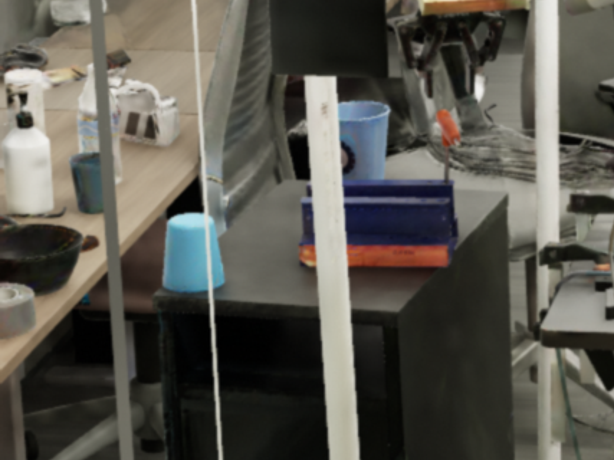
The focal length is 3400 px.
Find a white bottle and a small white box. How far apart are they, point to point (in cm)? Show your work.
White bottle: pixel (23, 193), depth ≈ 534.2 cm
Small white box: pixel (143, 124), depth ≈ 572.0 cm
Offset in the image plane ≈ 19.5 cm
Depth offset = 572.0 - 534.2 = 37.8 cm
Straight-line distance = √(offset in the image plane² + depth offset²) = √(19.5² + 37.8²) = 42.5 cm
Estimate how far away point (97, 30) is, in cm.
319.9
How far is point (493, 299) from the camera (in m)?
4.53
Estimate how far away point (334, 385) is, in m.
3.70
